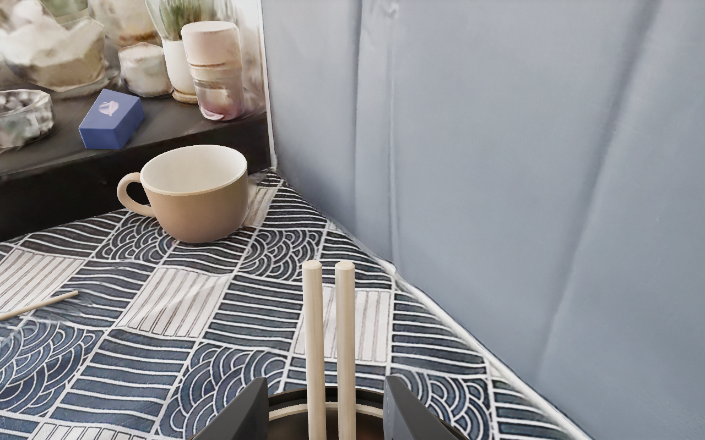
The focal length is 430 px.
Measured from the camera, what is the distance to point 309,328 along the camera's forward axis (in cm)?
11.4

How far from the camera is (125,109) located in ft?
1.643

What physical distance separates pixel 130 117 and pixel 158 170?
10.0cm

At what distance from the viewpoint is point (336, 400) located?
132 mm

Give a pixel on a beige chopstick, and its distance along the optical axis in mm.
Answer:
[350,394], 121 mm

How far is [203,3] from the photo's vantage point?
69.1cm

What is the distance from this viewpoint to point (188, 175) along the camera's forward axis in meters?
0.483

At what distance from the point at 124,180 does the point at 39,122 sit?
0.461 ft

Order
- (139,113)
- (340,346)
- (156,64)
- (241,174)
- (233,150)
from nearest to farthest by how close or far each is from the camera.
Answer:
(340,346), (241,174), (233,150), (139,113), (156,64)

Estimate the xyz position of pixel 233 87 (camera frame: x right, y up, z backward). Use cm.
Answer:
(-14.4, 16.0, -51.8)

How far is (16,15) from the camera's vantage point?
57.4 cm

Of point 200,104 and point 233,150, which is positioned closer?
point 233,150

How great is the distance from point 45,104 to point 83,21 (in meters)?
0.191

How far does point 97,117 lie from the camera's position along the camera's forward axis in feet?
1.578

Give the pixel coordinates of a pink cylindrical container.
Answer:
[212, 83]

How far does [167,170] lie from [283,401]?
0.392 m

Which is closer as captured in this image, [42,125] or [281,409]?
[281,409]

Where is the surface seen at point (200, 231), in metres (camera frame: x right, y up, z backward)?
(-0.150, -0.012, -0.423)

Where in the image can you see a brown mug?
(207, 210)

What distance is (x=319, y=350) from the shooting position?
4.59 inches
